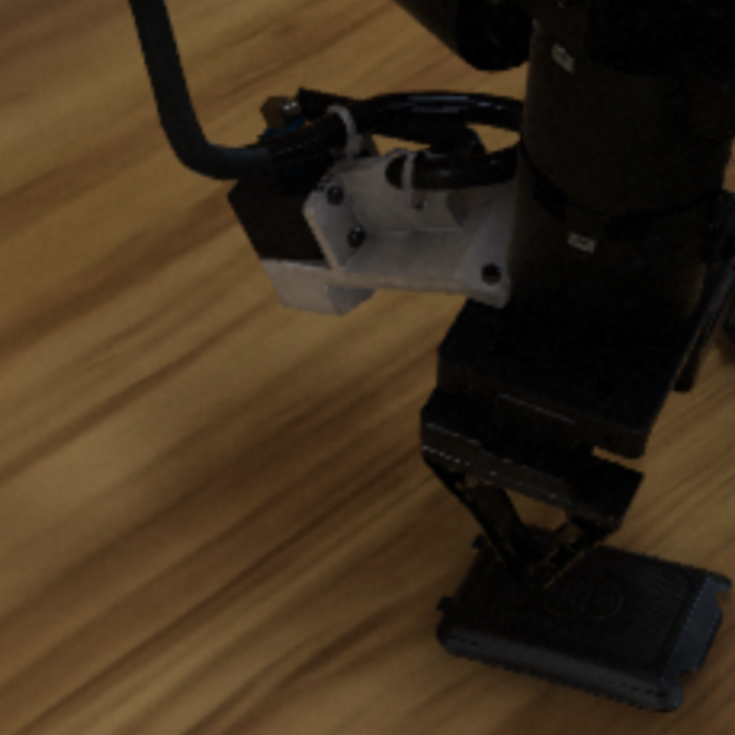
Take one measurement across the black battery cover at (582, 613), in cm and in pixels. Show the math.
Physical span: about 8.7 cm
Opposite edges: (461, 580), (709, 648)
Apparent span = sqrt((709 - 461)^2 + (648 - 580)^2) = 257 px
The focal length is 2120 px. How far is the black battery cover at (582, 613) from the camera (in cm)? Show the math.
Distance from the camera = focal length * physical span / apparent span = 2120 * 8.7 / 257 = 71.8 cm
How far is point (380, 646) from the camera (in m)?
0.70
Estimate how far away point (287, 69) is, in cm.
94.2
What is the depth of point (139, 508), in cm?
74.6
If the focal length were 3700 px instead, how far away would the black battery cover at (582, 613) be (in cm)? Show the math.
Distance from the camera = focal length * physical span / apparent span = 3700 * 8.7 / 257 = 125.3 cm
